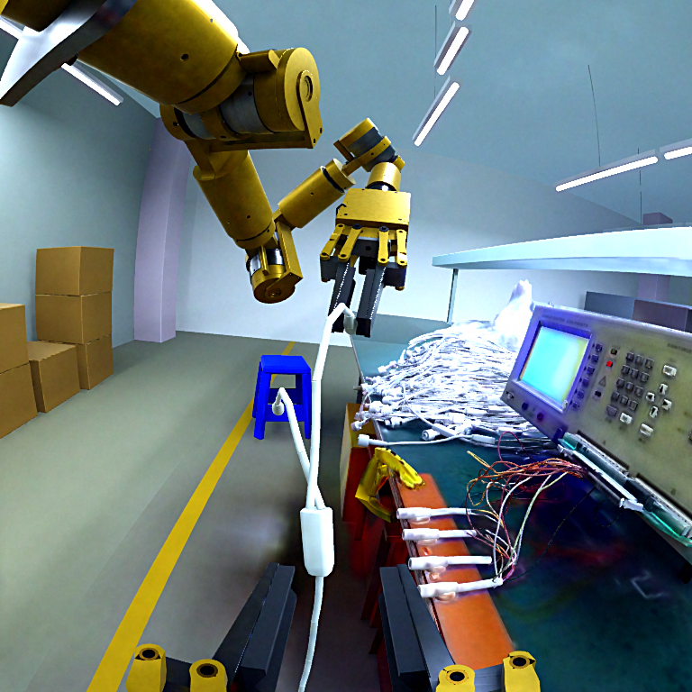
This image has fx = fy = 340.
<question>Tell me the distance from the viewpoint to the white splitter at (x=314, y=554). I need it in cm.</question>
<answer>15.8 centimeters</answer>
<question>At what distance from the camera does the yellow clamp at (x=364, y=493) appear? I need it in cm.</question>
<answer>45.5 centimeters</answer>
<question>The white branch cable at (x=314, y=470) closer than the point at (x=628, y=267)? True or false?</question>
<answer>True</answer>
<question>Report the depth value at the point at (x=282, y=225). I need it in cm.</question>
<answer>58.9 centimeters</answer>
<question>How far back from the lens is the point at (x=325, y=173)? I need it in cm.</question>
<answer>52.4 centimeters</answer>
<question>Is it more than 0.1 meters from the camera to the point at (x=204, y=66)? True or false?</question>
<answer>True</answer>
